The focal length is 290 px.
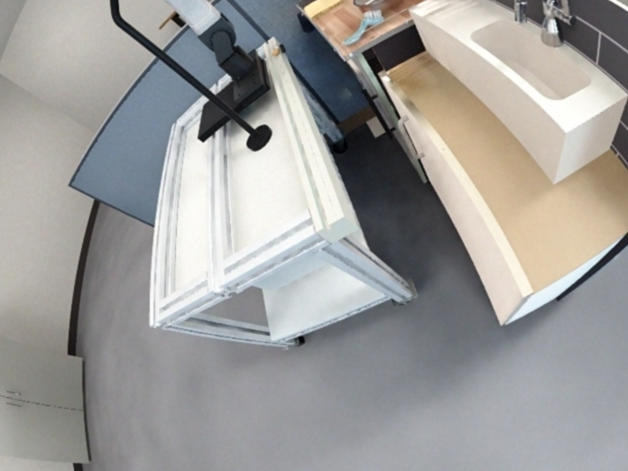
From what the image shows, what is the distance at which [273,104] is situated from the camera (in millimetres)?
579

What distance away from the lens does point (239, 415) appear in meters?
0.888

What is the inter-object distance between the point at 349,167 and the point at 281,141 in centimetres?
55.5

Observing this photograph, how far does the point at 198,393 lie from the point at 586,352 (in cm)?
132.5

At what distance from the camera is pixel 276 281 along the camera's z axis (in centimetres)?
71.8

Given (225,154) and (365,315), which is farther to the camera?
(365,315)

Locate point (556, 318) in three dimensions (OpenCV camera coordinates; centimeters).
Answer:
(57.8, 20.0, 50.8)

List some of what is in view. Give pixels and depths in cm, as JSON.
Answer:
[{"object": "yellow cloth", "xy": [321, 6], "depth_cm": 56.7}, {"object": "open drawer", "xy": [514, 278], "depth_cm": 25.8}]

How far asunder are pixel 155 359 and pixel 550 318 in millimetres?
1649

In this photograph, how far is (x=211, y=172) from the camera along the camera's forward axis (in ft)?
1.785

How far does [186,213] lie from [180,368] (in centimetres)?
91.0

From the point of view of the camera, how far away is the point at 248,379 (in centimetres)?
92.7

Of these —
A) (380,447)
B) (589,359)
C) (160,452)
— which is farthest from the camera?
(160,452)

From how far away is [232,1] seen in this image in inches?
23.42

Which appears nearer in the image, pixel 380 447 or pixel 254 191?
pixel 254 191

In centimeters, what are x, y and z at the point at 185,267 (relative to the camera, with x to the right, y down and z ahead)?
(-25.3, 6.3, 53.5)

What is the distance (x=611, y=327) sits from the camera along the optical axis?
0.409 m

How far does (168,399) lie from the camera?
1123 millimetres
